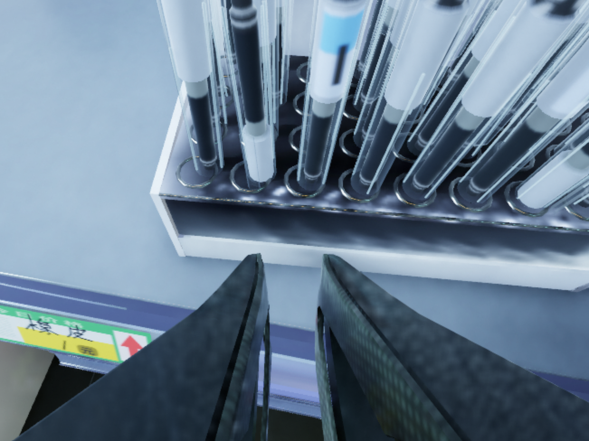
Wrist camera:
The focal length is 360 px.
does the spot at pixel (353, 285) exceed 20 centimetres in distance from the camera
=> nope
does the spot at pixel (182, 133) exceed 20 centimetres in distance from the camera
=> nope
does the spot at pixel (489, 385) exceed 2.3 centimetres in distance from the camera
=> yep
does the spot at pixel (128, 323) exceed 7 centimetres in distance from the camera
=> yep
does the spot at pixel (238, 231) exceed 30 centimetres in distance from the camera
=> nope
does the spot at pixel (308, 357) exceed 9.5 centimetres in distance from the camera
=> yep
